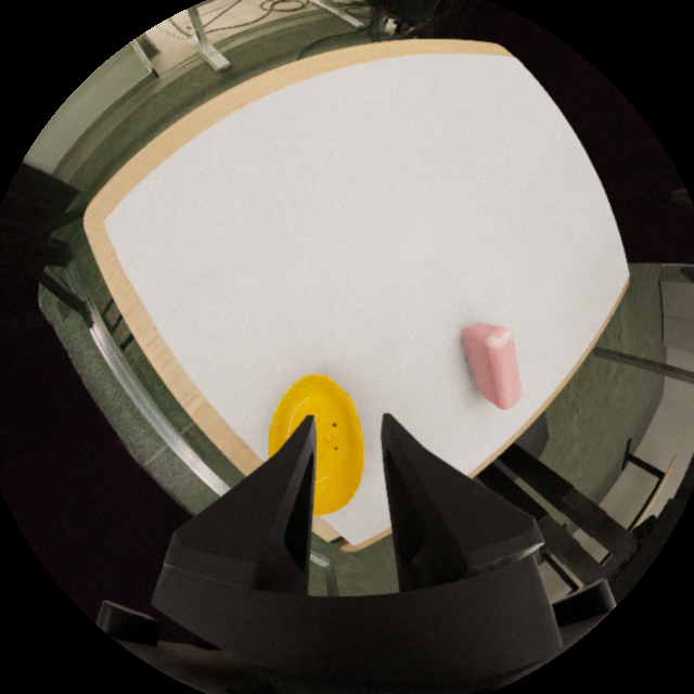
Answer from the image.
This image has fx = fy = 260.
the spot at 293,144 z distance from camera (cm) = 18.5
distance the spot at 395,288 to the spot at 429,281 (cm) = 3.6
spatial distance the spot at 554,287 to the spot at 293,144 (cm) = 34.6
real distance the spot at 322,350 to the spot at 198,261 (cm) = 13.7
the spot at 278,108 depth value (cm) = 17.3
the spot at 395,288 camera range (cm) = 22.3
